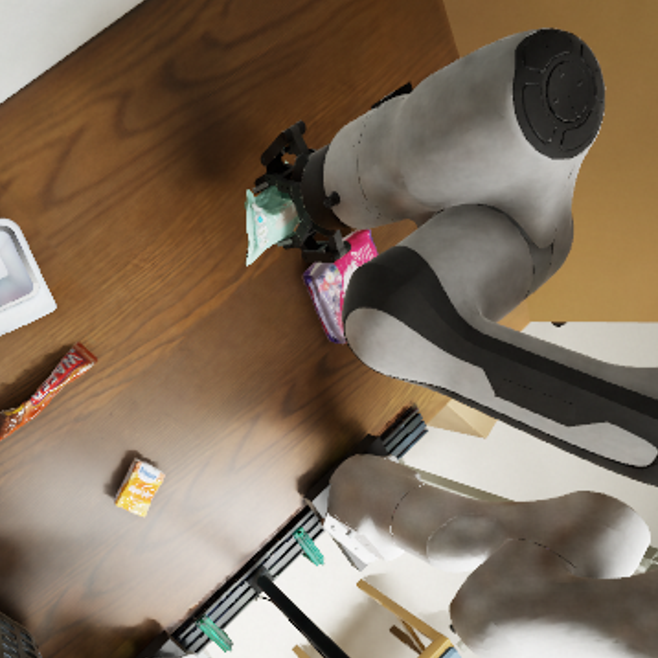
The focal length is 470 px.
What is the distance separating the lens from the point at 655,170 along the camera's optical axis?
912mm

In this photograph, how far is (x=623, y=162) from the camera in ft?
3.061

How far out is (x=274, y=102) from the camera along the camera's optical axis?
795mm

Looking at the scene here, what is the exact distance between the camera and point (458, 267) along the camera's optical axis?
38.0 cm

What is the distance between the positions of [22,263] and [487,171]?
458mm

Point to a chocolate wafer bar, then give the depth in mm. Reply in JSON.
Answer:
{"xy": [34, 405], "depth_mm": 532}

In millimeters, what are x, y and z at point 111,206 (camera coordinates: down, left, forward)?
(-156, 301, 642)

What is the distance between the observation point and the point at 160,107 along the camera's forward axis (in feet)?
2.259

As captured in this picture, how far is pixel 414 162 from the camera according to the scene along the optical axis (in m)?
0.400

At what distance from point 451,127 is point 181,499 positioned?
1.921 feet

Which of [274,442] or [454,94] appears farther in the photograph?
[274,442]

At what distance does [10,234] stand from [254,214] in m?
0.273

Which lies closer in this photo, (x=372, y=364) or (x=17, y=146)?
(x=372, y=364)

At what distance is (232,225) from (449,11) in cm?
49.4

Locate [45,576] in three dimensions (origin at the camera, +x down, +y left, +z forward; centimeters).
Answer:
(36.0, 42.0, 55.3)

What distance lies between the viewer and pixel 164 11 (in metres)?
0.695

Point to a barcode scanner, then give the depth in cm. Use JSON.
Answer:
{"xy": [21, 287], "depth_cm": 52.1}

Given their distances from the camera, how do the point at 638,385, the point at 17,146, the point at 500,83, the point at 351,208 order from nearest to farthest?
the point at 638,385 → the point at 500,83 → the point at 351,208 → the point at 17,146

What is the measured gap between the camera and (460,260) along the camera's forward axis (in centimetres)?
38.3
